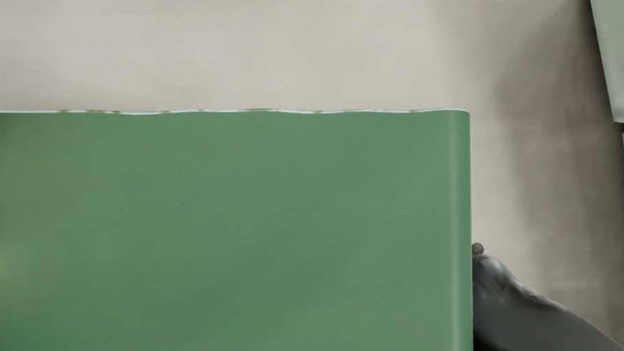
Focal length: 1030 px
Answer this for the image: point (311, 271) closer to the camera than point (550, 163)? (Y/N)
Answer: Y
What's the distance to point (377, 205) from the camera position in cm?
Answer: 7.1cm
distance from camera to point (613, 290) in cm?
Answer: 14.8cm
Distance of point (591, 264) from the lens in cm?
Answer: 14.8cm
